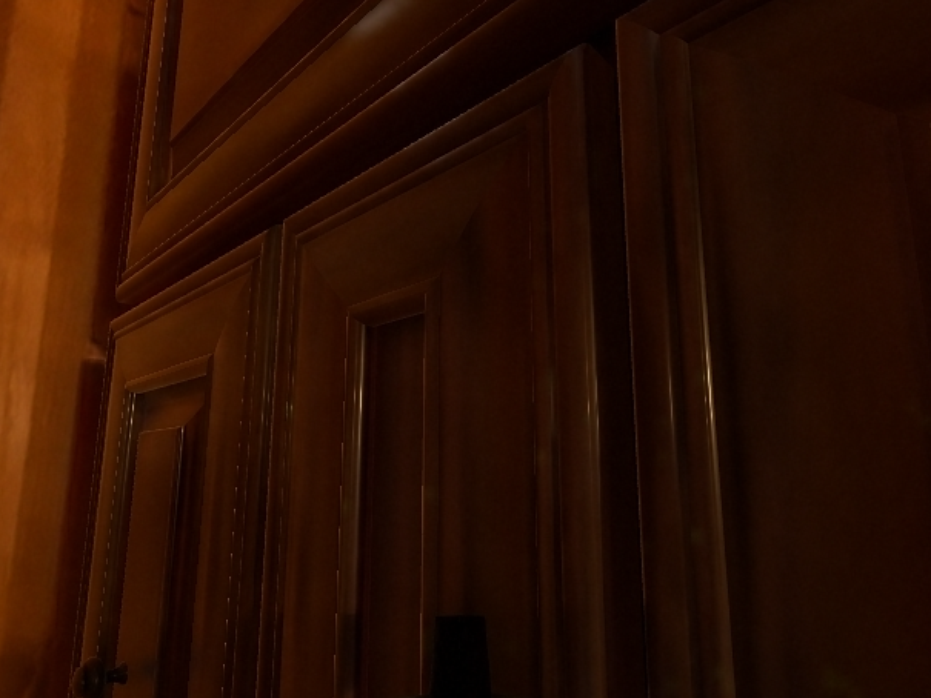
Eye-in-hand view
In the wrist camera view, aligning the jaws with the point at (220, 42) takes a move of one hundred forty-one millimetres left and two hundred thirty-three millimetres up.
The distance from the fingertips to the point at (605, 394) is seventy-six millimetres.
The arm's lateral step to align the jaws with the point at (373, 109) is thirty-two millimetres left.
